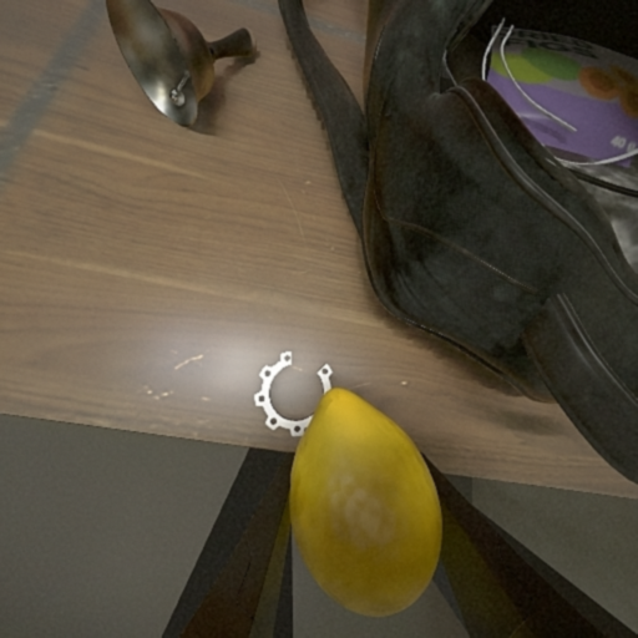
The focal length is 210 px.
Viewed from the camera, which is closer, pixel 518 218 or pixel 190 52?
pixel 518 218

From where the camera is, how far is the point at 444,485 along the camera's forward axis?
84mm

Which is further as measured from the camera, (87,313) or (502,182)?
(87,313)

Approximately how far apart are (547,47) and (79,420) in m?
0.449

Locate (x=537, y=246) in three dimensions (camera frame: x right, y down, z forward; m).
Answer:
(0.097, -0.032, 0.093)

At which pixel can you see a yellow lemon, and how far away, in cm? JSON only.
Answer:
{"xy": [370, 472], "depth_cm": 7.1}

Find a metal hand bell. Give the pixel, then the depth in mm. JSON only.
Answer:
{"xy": [156, 46], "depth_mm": 180}

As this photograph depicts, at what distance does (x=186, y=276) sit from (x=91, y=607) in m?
1.406

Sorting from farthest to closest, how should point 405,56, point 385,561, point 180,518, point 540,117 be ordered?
1. point 180,518
2. point 540,117
3. point 405,56
4. point 385,561

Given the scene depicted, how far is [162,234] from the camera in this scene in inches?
6.99

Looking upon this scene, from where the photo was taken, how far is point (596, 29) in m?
0.218

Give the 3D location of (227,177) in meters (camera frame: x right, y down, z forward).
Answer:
(-0.086, -0.133, 0.197)

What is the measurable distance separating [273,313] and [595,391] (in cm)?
18.1

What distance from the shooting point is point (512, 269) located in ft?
0.320

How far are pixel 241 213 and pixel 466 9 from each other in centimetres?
21.1

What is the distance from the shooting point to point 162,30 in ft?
0.578

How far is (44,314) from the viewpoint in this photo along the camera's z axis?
0.505 feet

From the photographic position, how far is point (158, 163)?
19.0 cm

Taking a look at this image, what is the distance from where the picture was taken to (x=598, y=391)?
86mm

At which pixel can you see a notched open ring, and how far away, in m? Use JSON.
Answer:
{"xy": [293, 424], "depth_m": 0.158}
